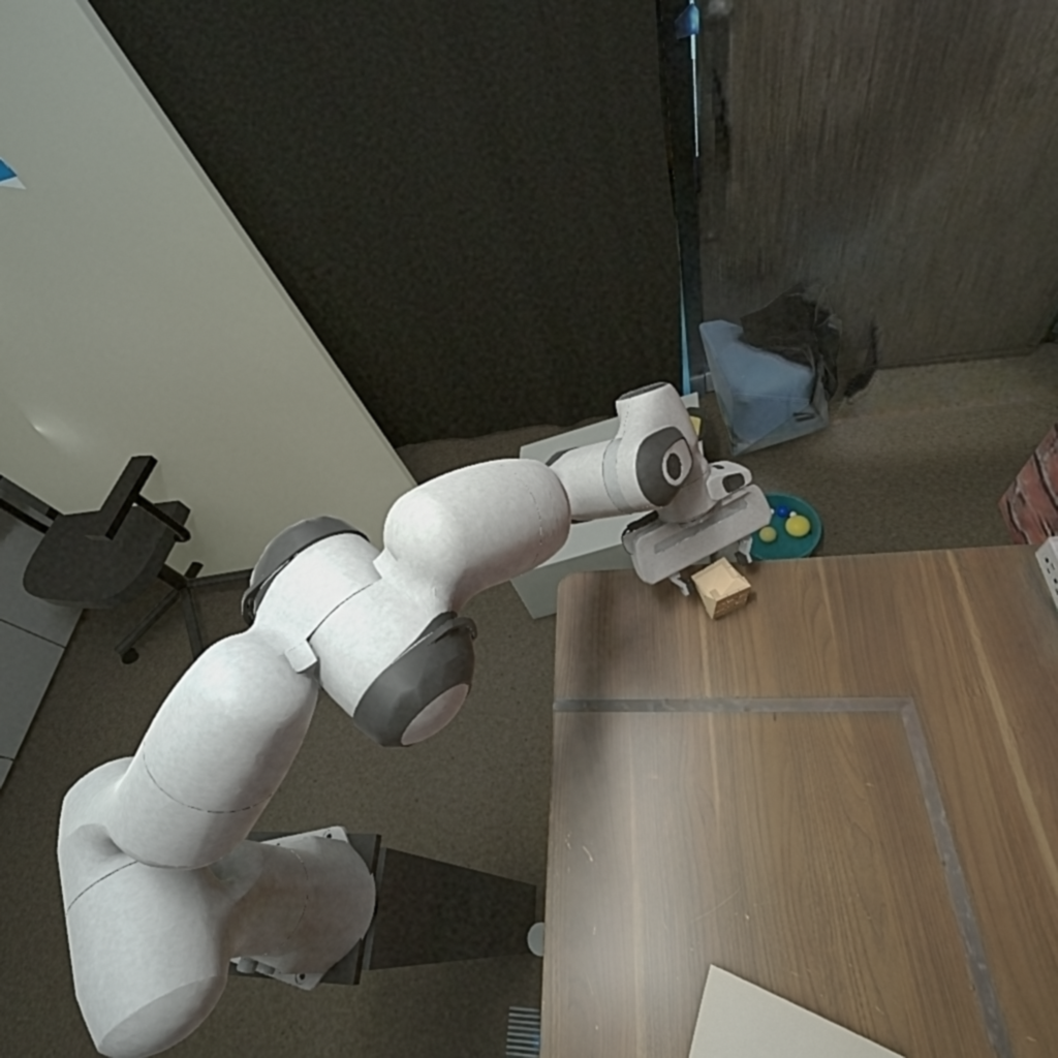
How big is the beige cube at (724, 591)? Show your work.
Physical size: about 7.6 cm
Opposite edges: (709, 566), (735, 609)
Size in pixels = sqrt((735 - 709)^2 + (609 - 566)^2) = 50 px
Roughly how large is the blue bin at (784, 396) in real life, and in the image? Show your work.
Physical size: about 42.6 cm
Opposite edges: (762, 309), (801, 435)
Size in pixels = sqrt((801 - 762)^2 + (435 - 309)^2) = 132 px
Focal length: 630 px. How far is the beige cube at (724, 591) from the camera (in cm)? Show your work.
Distance = focal length * physical size / size in pixels = 630 * 7.6 / 50 = 95.8 cm
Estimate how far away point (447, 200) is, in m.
1.607
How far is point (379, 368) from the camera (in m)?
2.129
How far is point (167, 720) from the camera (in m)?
0.458
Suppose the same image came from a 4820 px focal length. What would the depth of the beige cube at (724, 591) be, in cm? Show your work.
Distance = focal length * physical size / size in pixels = 4820 * 7.6 / 50 = 732.6 cm
